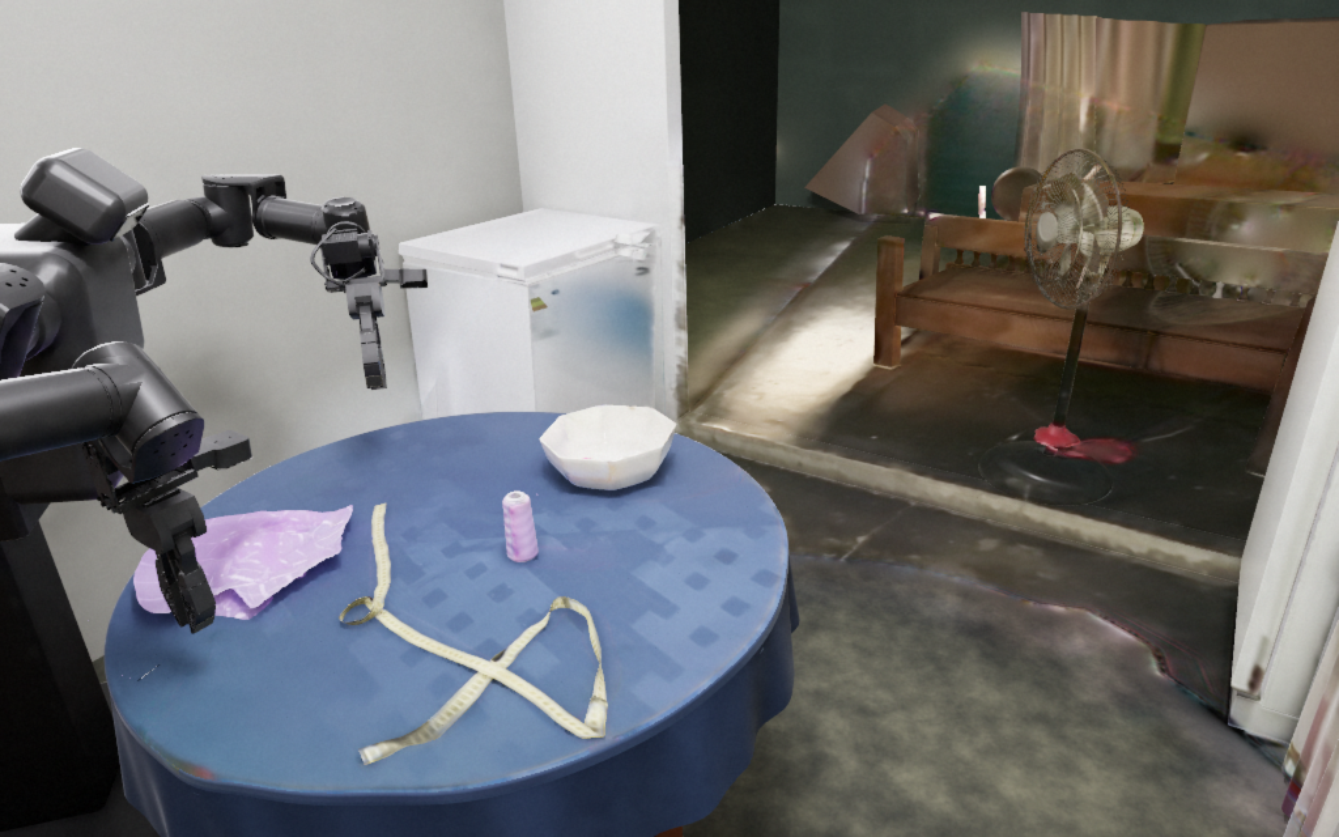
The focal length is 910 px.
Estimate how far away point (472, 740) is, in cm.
105.7
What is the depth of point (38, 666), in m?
1.390
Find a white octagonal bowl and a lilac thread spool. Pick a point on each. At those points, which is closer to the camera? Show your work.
White octagonal bowl: pixel (595, 434), depth ~ 171.5 cm
Lilac thread spool: pixel (522, 534), depth ~ 136.4 cm
Compare the depths: 136.4 < 171.5
Closer: lilac thread spool
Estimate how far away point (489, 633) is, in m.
1.235
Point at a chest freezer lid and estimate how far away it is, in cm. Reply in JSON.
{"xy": [538, 230], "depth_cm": 299.2}
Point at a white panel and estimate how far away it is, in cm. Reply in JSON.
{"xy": [1293, 518], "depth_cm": 180.5}
